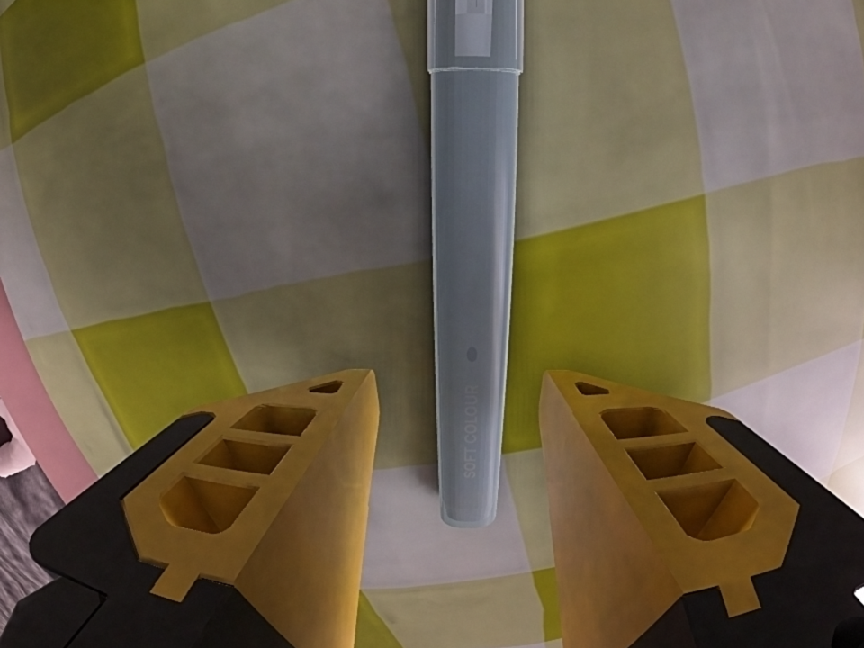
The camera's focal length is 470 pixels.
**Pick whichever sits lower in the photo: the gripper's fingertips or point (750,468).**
Point (750,468) is lower in the photo.

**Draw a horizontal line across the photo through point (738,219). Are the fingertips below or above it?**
The fingertips appear below point (738,219) in the photo.

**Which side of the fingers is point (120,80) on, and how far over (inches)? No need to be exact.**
Estimate: 3 inches to the left.

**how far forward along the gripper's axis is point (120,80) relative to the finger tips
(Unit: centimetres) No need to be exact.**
Point (120,80) is 2 centimetres ahead.

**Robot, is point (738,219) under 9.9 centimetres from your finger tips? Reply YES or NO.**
YES

